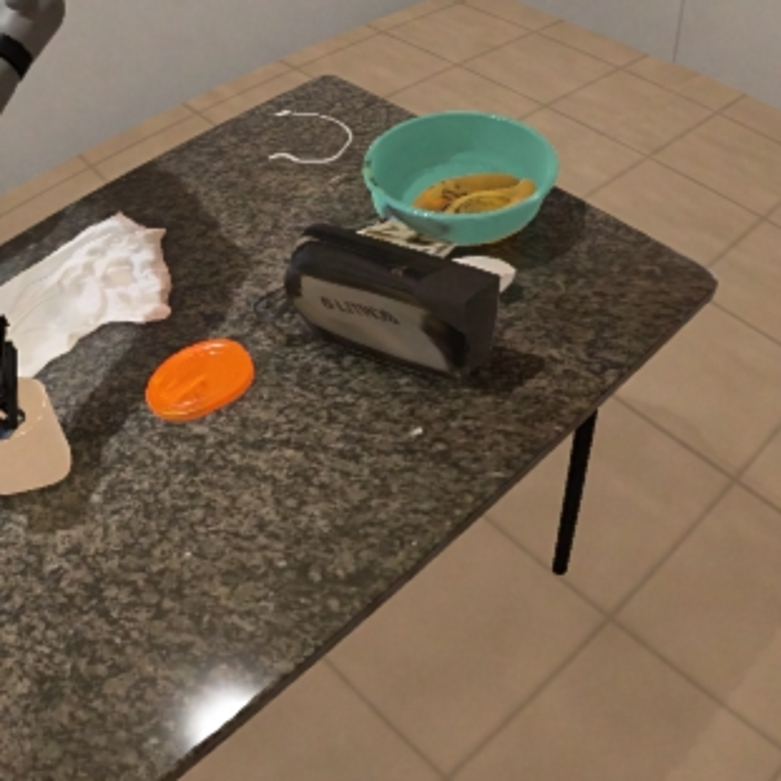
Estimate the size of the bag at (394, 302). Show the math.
Actual size ≈ 24.3 cm
Endpoints: (286, 268), (494, 334)
Apparent size = √((494 − 286)² + (334 − 268)²) = 218 px
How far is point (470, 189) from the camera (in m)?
1.13
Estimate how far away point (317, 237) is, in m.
0.89
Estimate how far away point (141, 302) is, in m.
0.99
